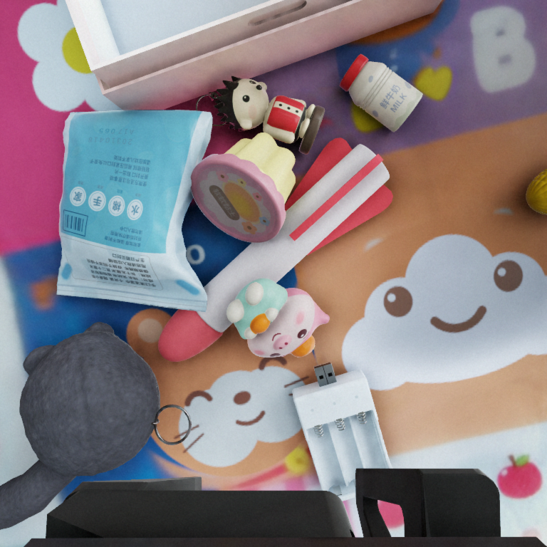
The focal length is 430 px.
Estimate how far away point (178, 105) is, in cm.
27.2
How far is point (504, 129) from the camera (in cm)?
27.1
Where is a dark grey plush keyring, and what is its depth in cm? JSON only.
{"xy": [72, 405], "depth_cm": 22.2}
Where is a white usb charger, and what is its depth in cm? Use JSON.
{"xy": [345, 410], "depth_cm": 27.1}
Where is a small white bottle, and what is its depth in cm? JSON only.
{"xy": [381, 89], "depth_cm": 24.5}
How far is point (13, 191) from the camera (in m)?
0.28
